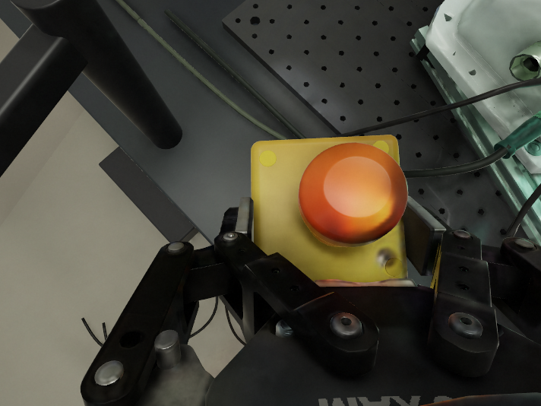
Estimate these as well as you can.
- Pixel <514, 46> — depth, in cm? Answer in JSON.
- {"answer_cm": 24.4}
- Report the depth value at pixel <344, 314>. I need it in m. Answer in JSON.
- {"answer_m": 0.073}
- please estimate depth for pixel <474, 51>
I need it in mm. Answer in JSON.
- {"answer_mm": 273}
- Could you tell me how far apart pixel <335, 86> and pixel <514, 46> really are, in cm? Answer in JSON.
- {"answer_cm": 14.3}
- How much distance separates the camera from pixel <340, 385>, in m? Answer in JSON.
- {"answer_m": 0.069}
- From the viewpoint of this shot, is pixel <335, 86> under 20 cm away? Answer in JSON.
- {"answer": false}
